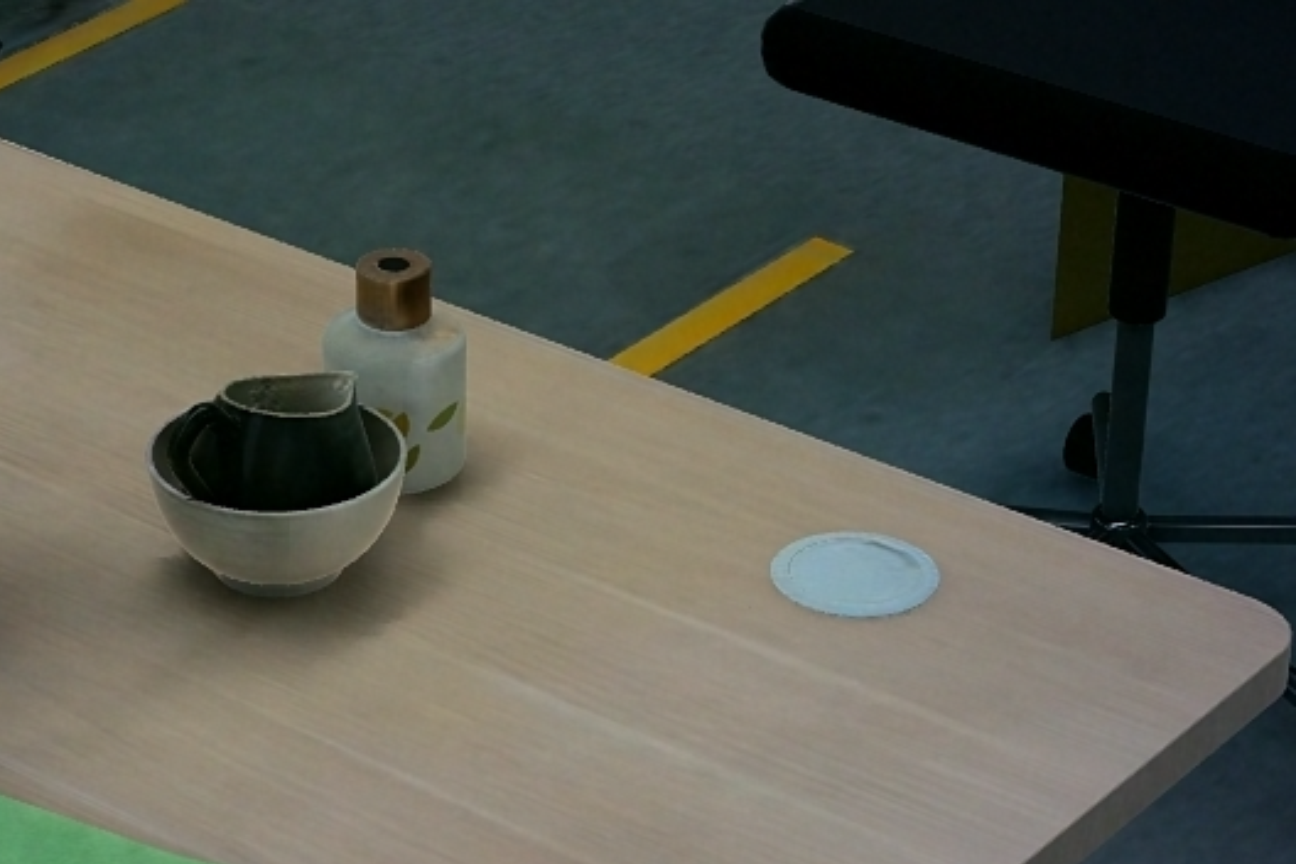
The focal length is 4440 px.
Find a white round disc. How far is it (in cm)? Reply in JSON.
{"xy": [838, 570], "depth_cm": 202.0}
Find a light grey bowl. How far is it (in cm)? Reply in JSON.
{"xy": [308, 551], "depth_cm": 196.0}
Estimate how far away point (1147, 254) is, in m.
3.235
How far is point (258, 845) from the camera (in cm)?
182.6
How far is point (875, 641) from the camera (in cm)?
197.1
